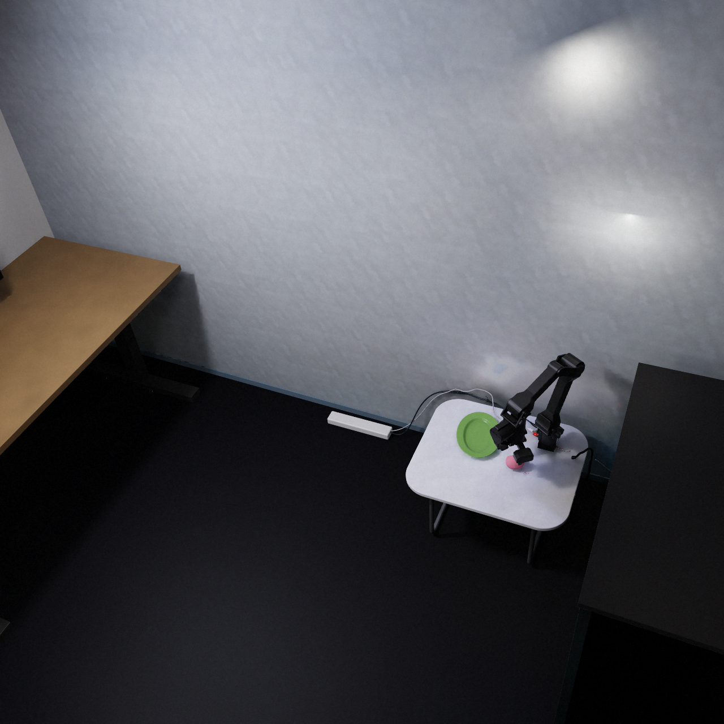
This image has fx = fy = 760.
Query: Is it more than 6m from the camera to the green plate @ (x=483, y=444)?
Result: no
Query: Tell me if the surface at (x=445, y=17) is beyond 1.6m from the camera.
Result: yes
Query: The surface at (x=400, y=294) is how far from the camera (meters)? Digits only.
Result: 2.90
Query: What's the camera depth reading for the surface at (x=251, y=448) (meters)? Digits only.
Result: 3.40
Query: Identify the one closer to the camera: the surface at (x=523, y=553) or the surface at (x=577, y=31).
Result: surface at (x=577, y=31)
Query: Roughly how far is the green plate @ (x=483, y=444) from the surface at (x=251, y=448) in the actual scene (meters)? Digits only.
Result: 1.09
